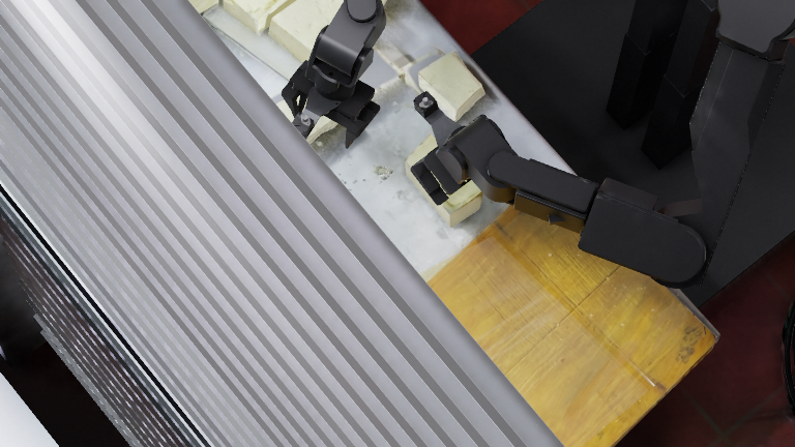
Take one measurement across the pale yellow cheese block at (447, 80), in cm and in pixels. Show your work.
Physical size ≈ 8.8 cm
Edges: (432, 63), (472, 106)
Size in the image = sqrt((472 - 432)^2 + (106 - 63)^2) = 59 px
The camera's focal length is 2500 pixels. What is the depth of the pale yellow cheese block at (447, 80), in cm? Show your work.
Distance from the camera = focal length * physical size / size in the image = 2500 * 8.8 / 59 = 372.9 cm
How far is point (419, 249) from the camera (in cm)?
369.7
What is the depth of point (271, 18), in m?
3.769
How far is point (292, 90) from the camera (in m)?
3.558
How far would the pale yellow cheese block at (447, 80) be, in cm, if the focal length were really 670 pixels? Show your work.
Distance from the camera = focal length * physical size / size in the image = 670 * 8.8 / 59 = 99.9 cm
